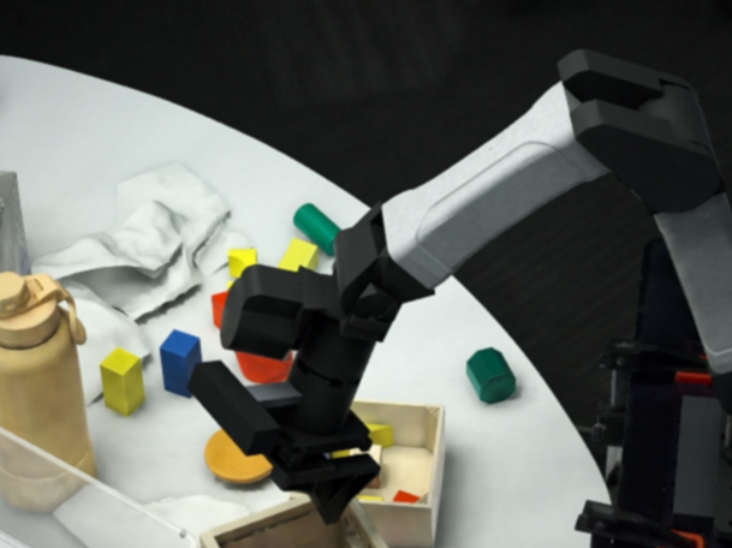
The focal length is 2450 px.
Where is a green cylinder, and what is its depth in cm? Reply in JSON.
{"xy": [310, 225], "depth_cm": 256.3}
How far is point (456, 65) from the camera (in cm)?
391.1
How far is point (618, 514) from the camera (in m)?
2.065
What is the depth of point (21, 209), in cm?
249.6
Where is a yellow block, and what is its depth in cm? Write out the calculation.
Location: (123, 368)
Endpoints: (118, 347), (126, 416)
Apparent span = sqrt((126 - 118)^2 + (416 - 347)^2) = 69 px
True span: about 7.0 cm
Depth = focal length * true span / apparent span = 2450 * 7.0 / 69 = 248.6 cm
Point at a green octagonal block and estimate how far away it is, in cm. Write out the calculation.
Location: (494, 368)
Endpoints: (476, 351), (504, 401)
Apparent span = sqrt((504 - 476)^2 + (401 - 351)^2) = 57 px
True span: about 5.7 cm
Depth = focal length * true span / apparent span = 2450 * 5.7 / 57 = 245.0 cm
